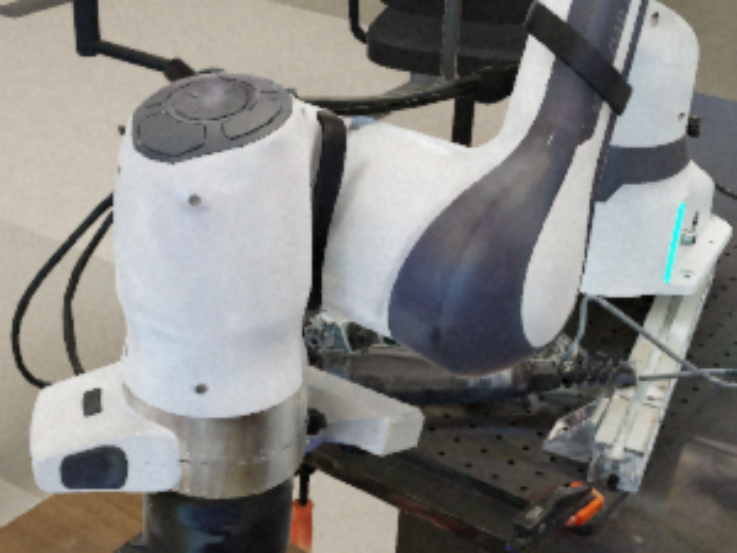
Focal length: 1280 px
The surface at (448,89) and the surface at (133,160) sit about 169 mm from each other.
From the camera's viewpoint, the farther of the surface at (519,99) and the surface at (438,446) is the surface at (438,446).
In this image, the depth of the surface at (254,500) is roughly 600 mm.
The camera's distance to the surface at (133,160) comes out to 531 mm.
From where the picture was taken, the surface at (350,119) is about 611 mm away.
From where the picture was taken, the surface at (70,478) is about 576 mm away.
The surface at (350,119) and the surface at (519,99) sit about 82 mm from each other.
